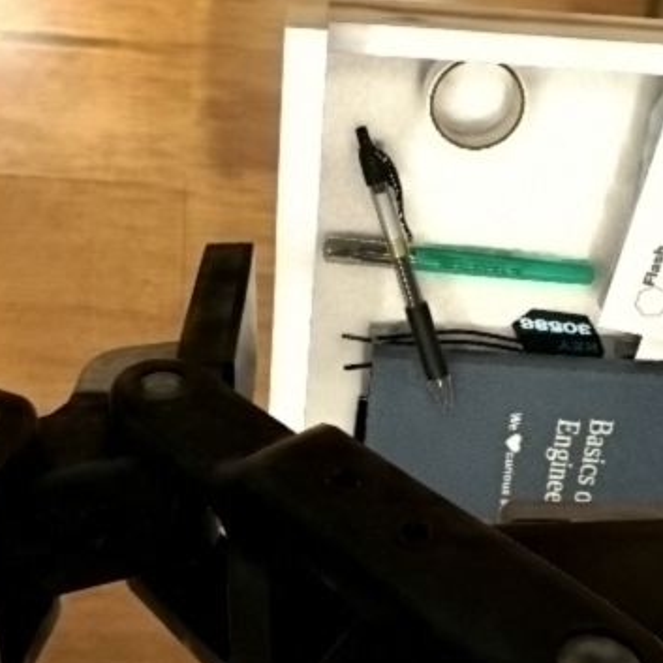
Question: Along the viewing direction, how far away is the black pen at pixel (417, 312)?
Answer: 20 inches.

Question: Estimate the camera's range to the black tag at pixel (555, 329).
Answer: 21 inches.

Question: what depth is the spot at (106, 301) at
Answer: 42 inches.

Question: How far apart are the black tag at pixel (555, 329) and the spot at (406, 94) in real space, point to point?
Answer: 6 inches.

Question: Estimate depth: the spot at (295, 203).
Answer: 16 inches.

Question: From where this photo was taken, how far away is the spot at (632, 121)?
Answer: 19 inches.

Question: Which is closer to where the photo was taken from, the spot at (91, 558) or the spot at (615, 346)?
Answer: The spot at (91, 558).

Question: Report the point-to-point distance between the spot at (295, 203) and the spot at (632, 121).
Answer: 7 inches.

